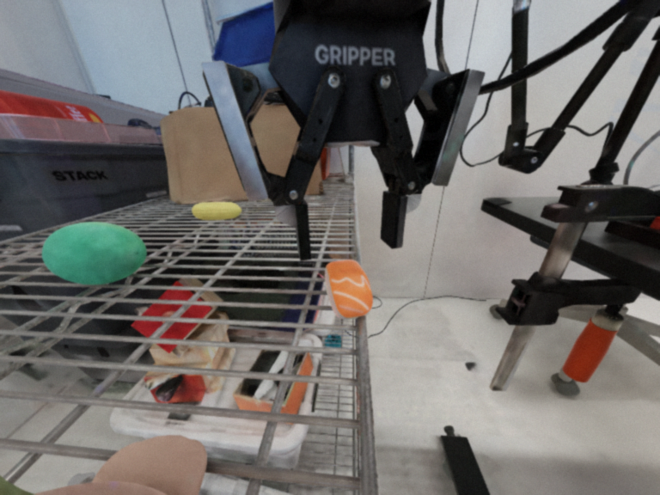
Farther one, the orange sushi toy located at (345,286) or the green toy located at (89,251)? Tell me briefly.
That would be the green toy.
quick q: the point at (200,336) under 20 centimeters from the cam? Return a boolean.
false
The point at (9,474) or the point at (615,271), which one's closer? Tell me briefly.
The closer one is the point at (9,474).
